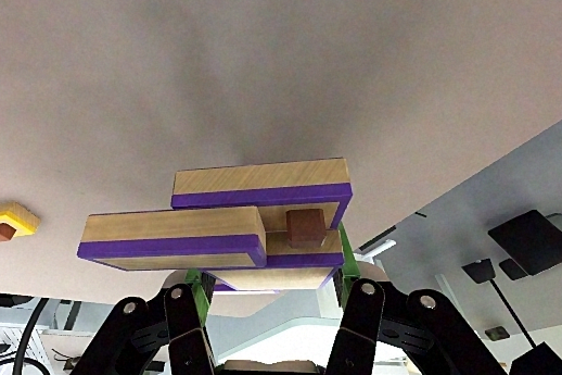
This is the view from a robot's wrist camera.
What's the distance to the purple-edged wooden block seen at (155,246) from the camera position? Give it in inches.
~3.4 in
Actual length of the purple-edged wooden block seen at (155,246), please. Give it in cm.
~6.5 cm
